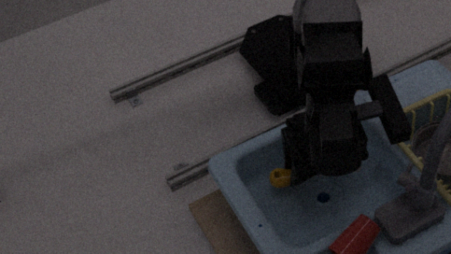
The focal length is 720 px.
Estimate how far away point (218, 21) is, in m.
1.335
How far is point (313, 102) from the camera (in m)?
0.848
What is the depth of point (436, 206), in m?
0.908
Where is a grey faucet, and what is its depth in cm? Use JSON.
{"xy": [402, 214], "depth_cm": 90.0}
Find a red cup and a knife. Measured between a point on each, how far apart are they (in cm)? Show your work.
Red cup: pixel (361, 232), depth ≈ 86.7 cm
Knife: pixel (281, 174), depth ≈ 99.9 cm
Difference across the image ≈ 11.3 cm
Depth difference = 99.9 − 86.7 = 13.2 cm
Distance = √(difference across the image² + depth difference²) = √(11.3² + 13.2²) = 17.4 cm
